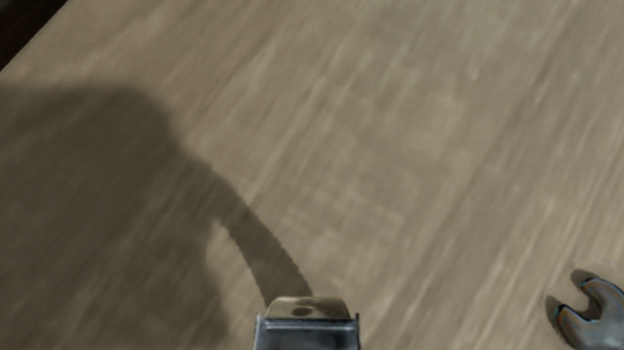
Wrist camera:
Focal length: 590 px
Q1. Tell me how far into the scene the dark open-end wrench at (x=592, y=336) sits, measured from the camera. Round it. Tell me briefly.
A1. Depth: 0.19m.

Q2. What is the Euclidean distance between the spot at (x=333, y=181) and the dark open-end wrench at (x=592, y=336)? Round it. Answer in a sentence.
A2. My estimate is 0.10m.

Q3. What depth would a depth sensor at the camera report for the spot at (x=563, y=256)? Round it. Tell me briefly.
A3. Estimated at 0.20m.

Q4. If I'm looking through this camera, how far away is the spot at (x=449, y=86)? Round it. Tell me briefly.
A4. Estimated at 0.23m.

Q5. What's the camera's distance to the spot at (x=10, y=217)? Round it. Answer in a sentence.
A5. The depth is 0.21m.

Q6. What's the camera's distance to the spot at (x=333, y=181)? Round it. Answer in a sentence.
A6. I'd say 0.21m.

